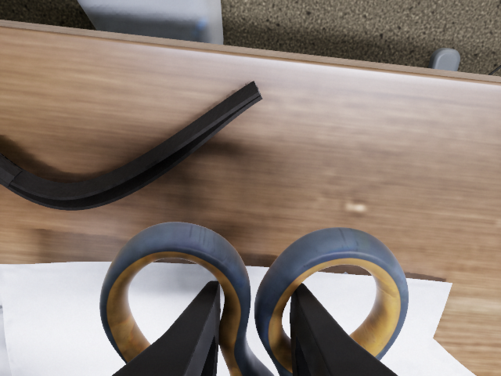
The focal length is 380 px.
**Question:** In the approach direction, what's the distance between the fingertips and point [497, 222], in m? Number only.
**Answer:** 0.070

**Question:** TCP to point [461, 155], side/vertical/depth components, in m?
**Answer:** right by 0.089 / up by 0.018 / forward by 0.070

**Question:** Distance, please: fingertips to point [481, 311]. Answer in m. Number only.
**Answer:** 0.158

**Question:** Left or right of the gripper: point [497, 222]?
**Answer:** right

